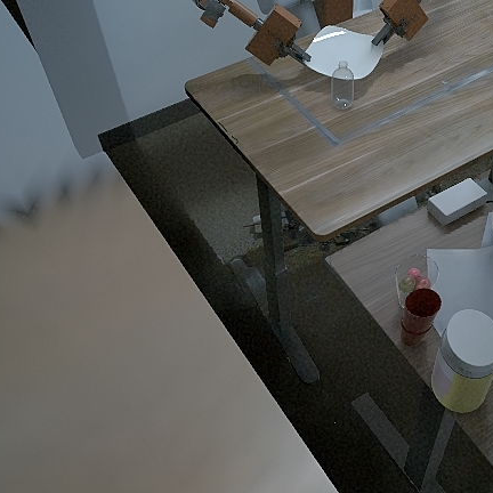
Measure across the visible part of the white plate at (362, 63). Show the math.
True size ≈ 21.6 cm
Edge pixels: (310, 45), (377, 63)
Size in pixels = √((377 − 310)² + (63 − 45)²) = 69 px
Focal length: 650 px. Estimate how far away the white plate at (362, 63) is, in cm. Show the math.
Depth = focal length × true size ÷ size in pixels = 650 × 21.6 ÷ 69 = 203.5 cm
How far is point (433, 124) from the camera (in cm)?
183.2
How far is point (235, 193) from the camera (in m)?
2.881
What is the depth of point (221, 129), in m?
1.833
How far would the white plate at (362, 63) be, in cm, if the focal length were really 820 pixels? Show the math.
Depth = focal length × true size ÷ size in pixels = 820 × 21.6 ÷ 69 = 256.7 cm
